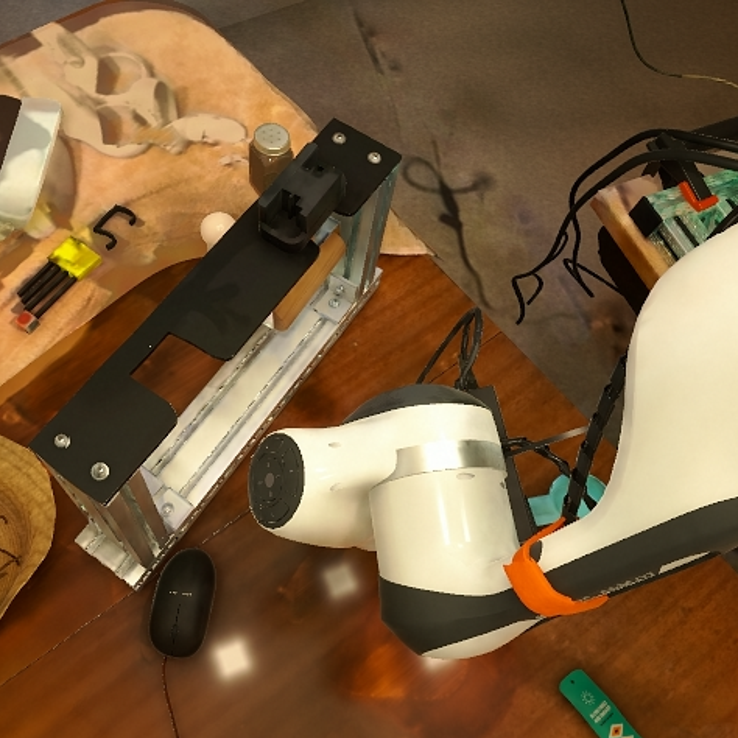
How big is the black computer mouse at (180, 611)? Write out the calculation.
Real span: about 10.9 cm
Opposite edges: (171, 656), (194, 548)
Span in the image = sqrt((194 - 171)^2 + (656 - 548)^2) = 110 px
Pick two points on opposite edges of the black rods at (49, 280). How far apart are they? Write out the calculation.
Real span: about 10.8 cm
Opposite edges: (23, 304), (87, 247)
Span in the image = sqrt((87 - 23)^2 + (304 - 247)^2) = 86 px
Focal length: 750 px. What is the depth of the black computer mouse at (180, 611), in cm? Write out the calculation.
Distance = focal length * real span / span in the image = 750 * 10.9 / 110 = 74.3 cm
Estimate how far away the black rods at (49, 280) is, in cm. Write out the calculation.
Distance = focal length * real span / span in the image = 750 * 10.8 / 86 = 94.2 cm
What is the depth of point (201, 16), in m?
1.172
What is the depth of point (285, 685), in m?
0.749
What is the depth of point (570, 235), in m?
1.960
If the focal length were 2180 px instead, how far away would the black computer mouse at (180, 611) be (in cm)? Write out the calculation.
Distance = focal length * real span / span in the image = 2180 * 10.9 / 110 = 216.0 cm
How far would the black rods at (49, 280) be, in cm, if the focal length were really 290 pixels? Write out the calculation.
Distance = focal length * real span / span in the image = 290 * 10.8 / 86 = 36.4 cm
